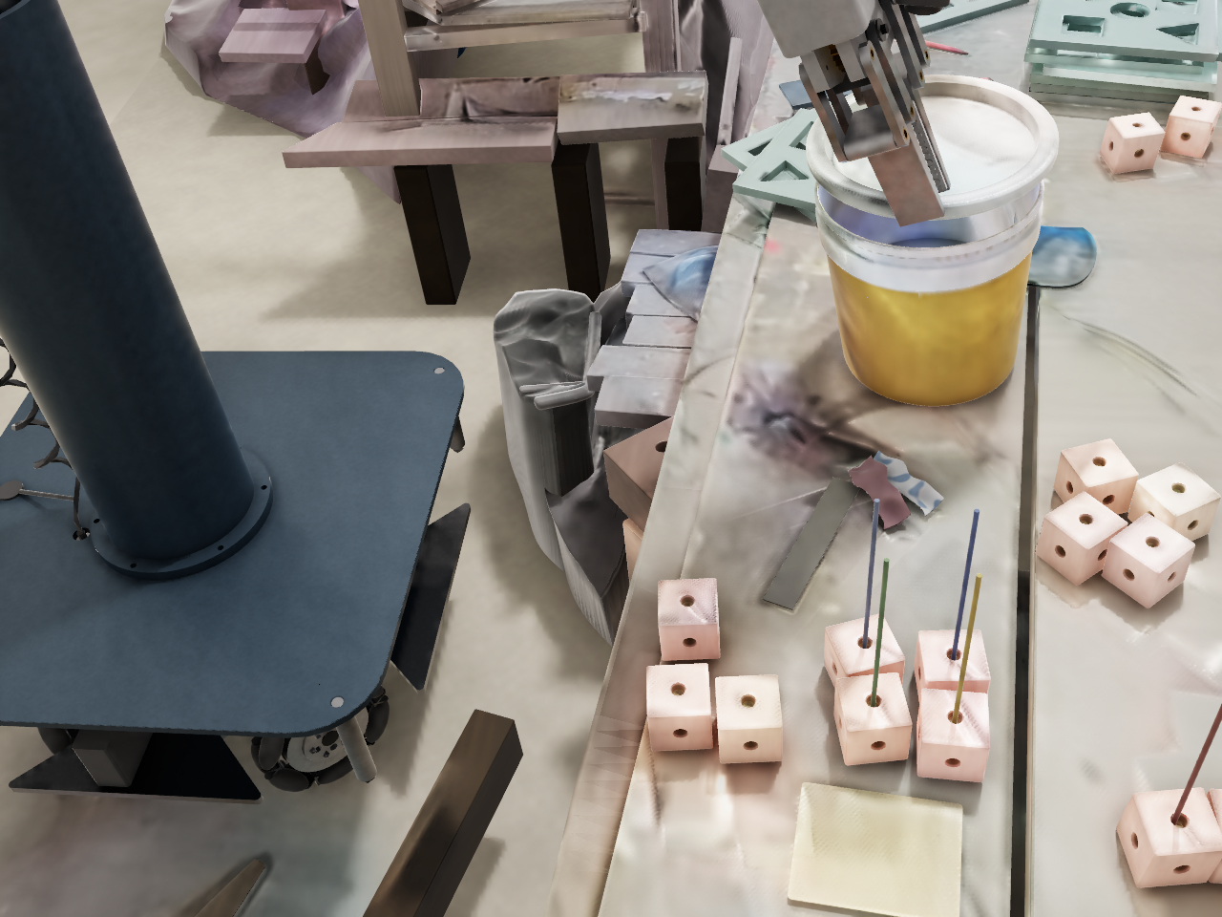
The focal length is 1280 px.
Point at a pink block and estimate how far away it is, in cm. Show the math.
Pixel: (868, 743)
Opposite edges: (868, 675), (877, 762)
Size in pixels = √((877 − 868)² + (762 − 675)²) = 87 px
True size ≈ 4.0 cm
Distance = focal length × true size ÷ size in pixels = 1280 × 4.0 ÷ 87 = 58.9 cm
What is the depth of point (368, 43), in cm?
176.7
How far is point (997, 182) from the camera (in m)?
0.66
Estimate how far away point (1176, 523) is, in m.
0.66
